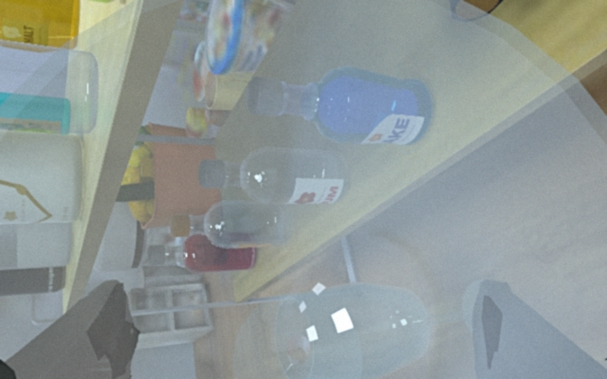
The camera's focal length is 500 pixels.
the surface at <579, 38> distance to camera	20.6 cm
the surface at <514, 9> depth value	23.5 cm
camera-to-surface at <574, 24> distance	20.9 cm
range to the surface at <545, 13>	22.1 cm
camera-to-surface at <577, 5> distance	20.8 cm
